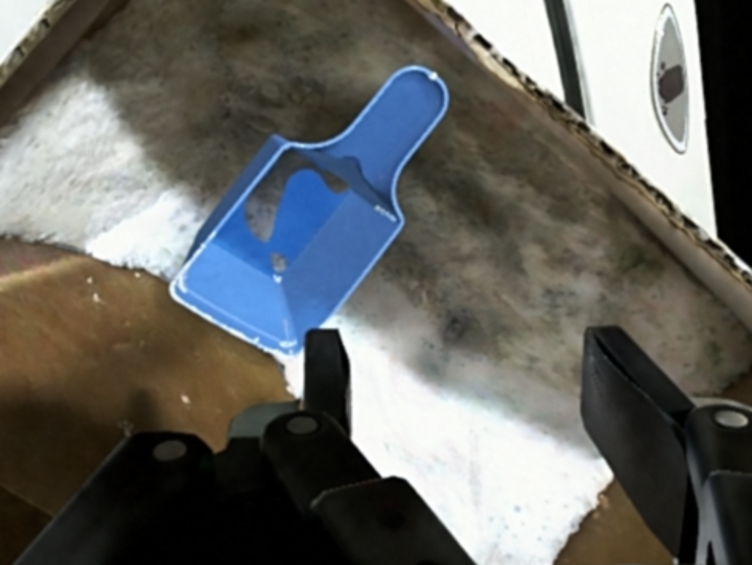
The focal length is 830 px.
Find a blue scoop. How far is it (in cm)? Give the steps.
Pixel: (356, 220)
Edges: (223, 328), (423, 68)
Span in pixels = sqrt((423 - 223)^2 + (328 - 68)^2) = 328 px
True span ≈ 12.9 cm
Distance = focal length * true span / span in pixels = 830 * 12.9 / 328 = 32.6 cm
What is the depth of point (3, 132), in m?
0.255
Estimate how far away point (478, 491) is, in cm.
36.6
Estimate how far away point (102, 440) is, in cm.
24.7
